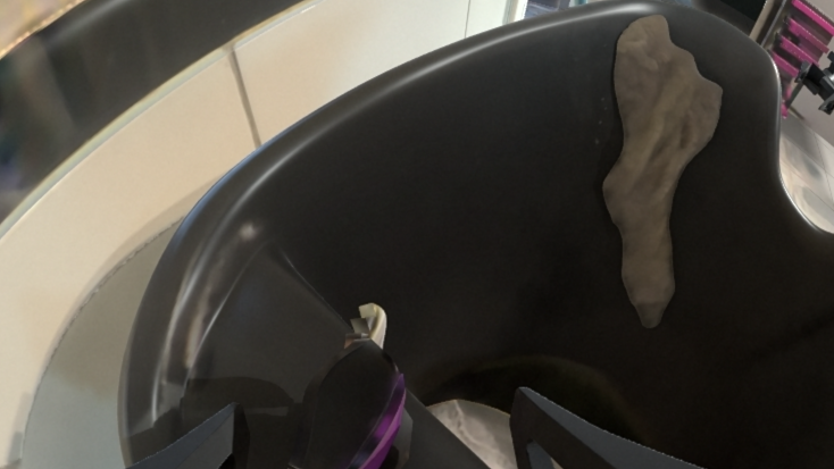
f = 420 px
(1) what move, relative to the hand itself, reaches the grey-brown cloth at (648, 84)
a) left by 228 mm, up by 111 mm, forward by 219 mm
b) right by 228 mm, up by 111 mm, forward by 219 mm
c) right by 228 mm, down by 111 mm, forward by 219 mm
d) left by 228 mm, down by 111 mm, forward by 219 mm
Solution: b)
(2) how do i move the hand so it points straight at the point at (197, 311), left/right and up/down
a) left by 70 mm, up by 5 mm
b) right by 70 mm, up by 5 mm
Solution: a)
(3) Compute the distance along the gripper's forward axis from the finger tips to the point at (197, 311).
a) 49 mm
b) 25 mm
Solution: a)
